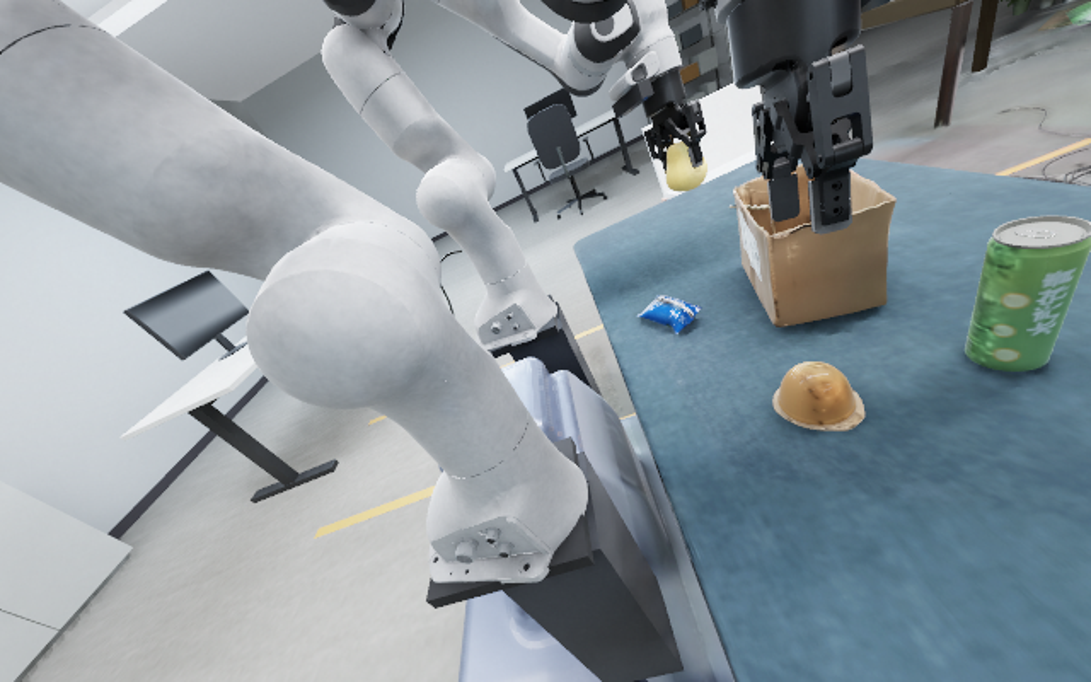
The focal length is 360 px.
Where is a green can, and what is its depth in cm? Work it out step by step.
Location: (1032, 299)
Opposite edges: (1011, 371), (1045, 216)
Apparent size = sqrt((1045 - 1011)^2 + (371 - 216)^2) = 159 px
Actual size: about 15.0 cm
Distance = focal length * actual size / apparent size = 360 * 15.0 / 159 = 34.0 cm
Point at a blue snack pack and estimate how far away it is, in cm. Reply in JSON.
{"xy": [662, 306], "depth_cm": 66.4}
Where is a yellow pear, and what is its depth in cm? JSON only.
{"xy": [684, 171], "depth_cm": 68.9}
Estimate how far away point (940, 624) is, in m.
0.265
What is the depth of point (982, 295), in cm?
35.9
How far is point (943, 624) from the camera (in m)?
0.264
